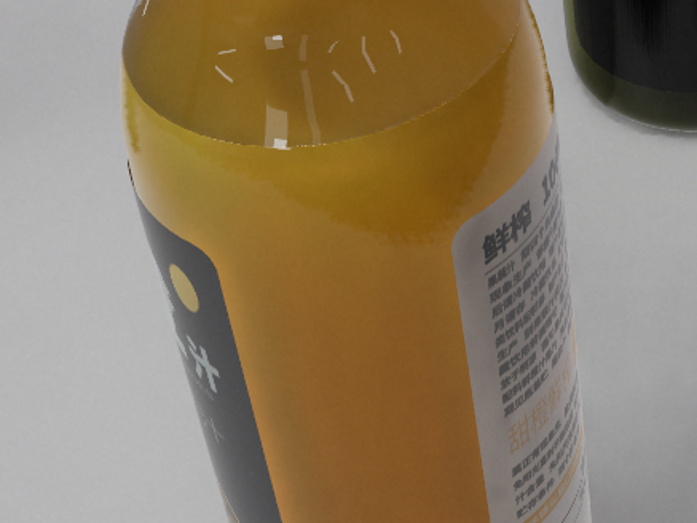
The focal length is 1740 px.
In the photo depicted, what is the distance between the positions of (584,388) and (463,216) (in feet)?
0.497

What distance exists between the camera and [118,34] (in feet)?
1.478

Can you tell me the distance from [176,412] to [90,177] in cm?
8.1

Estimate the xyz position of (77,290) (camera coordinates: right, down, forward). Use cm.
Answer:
(-5.9, 0.6, 38.1)

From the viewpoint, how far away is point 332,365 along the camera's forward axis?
20.5 centimetres

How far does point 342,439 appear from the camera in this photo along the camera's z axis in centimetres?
21.4

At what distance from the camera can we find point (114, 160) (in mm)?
412

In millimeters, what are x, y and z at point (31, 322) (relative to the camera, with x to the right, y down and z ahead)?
(-68, 13, 375)

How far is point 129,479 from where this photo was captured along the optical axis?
33.9 cm

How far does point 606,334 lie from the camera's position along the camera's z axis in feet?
1.147

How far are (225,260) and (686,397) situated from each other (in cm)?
15.9

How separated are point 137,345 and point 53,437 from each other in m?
0.028

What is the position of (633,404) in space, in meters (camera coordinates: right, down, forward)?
(0.054, 0.027, 0.335)

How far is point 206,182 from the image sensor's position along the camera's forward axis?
0.630ft

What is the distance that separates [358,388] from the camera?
0.208 meters

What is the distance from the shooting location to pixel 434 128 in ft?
0.616
